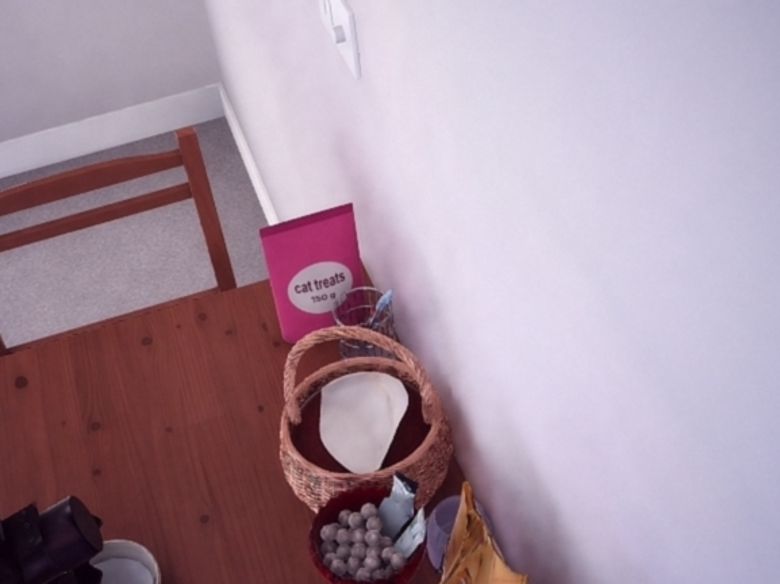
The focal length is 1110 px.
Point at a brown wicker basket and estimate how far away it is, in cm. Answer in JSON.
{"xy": [289, 468], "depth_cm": 127.9}
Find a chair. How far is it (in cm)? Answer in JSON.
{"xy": [111, 173], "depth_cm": 163.4}
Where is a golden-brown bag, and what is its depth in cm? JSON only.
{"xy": [475, 563], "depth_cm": 98.9}
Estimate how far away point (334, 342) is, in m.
1.523
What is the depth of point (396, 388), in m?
1.289
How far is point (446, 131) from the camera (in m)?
0.984
